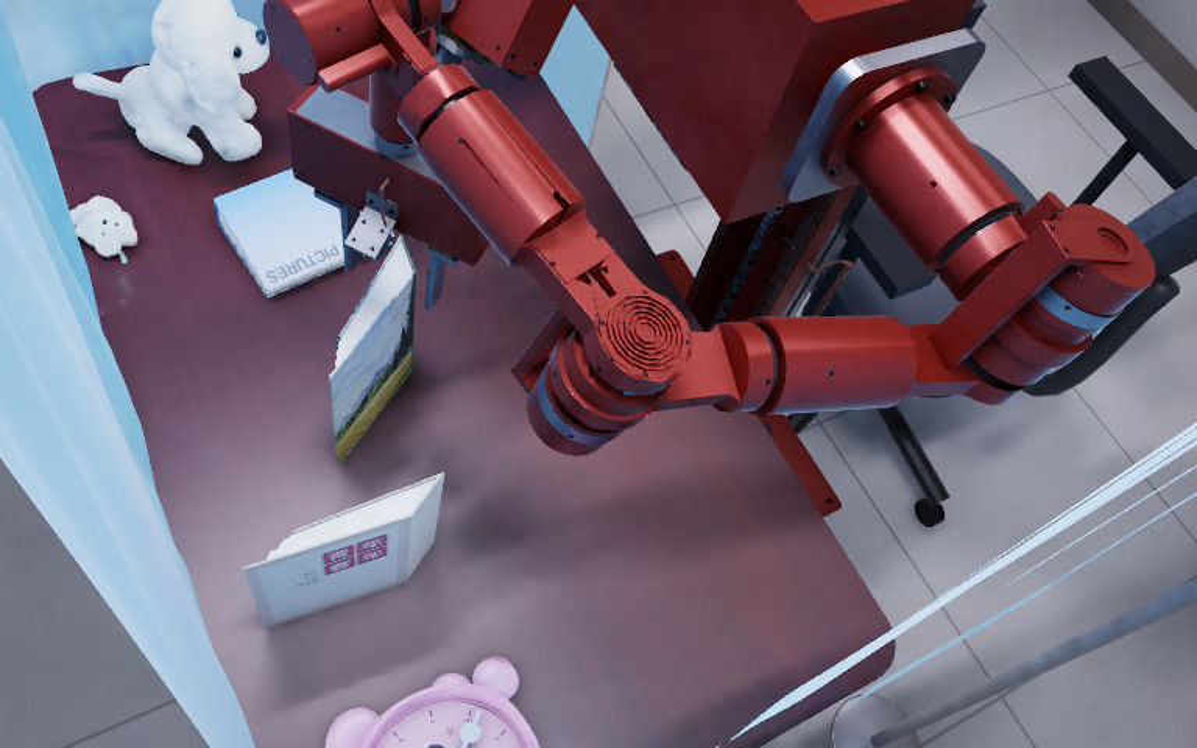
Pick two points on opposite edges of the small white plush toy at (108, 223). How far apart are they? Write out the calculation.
Real size ≈ 5.0 cm
Endpoints: (91, 244), (121, 209)
Apparent size = √((121 − 91)² + (244 − 209)²) = 46 px
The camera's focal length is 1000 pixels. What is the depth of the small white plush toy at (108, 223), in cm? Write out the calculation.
Depth = focal length × real size ÷ apparent size = 1000 × 5.0 ÷ 46 = 108.7 cm
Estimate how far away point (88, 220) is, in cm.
106.8
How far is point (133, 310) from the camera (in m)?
1.054
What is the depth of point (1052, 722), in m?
1.789
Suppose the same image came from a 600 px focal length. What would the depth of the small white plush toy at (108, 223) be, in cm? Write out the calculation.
Depth = focal length × real size ÷ apparent size = 600 × 5.0 ÷ 46 = 65.2 cm
